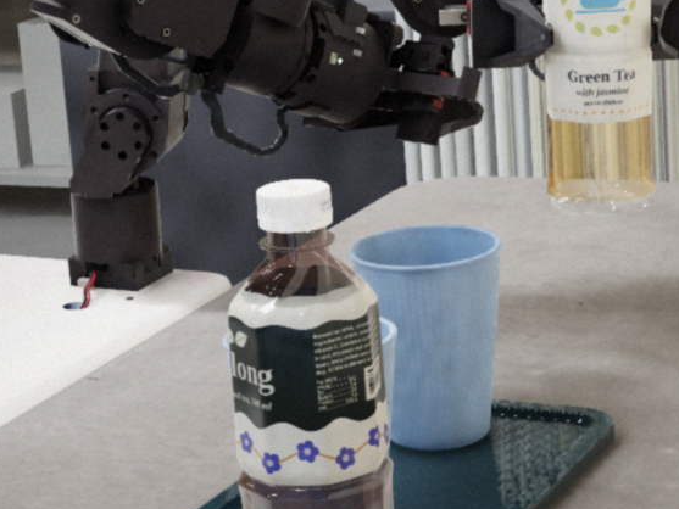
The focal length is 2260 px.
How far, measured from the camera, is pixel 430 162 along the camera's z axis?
2.633 meters

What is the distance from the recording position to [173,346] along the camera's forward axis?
1.451 meters

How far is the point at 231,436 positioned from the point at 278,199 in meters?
0.395

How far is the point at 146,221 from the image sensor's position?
1.569 metres

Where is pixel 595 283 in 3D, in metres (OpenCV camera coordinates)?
(0.172, 0.019, 1.520)

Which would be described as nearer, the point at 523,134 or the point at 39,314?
the point at 39,314

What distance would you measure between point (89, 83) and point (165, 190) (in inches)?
67.04

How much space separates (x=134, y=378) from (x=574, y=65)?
1.091 ft

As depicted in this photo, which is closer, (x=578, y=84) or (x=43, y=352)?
(x=578, y=84)

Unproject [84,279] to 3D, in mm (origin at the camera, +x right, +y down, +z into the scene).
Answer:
(-178, 17, 1577)

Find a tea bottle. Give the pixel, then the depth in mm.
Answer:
(599, 166), 1318 mm

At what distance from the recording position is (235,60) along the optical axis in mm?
1195

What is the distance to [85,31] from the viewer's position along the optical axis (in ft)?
3.776

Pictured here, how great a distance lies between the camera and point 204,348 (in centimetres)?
144.1

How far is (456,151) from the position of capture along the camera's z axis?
2617 millimetres

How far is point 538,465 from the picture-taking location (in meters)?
1.183

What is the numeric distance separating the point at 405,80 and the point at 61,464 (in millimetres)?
286

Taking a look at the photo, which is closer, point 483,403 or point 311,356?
point 311,356
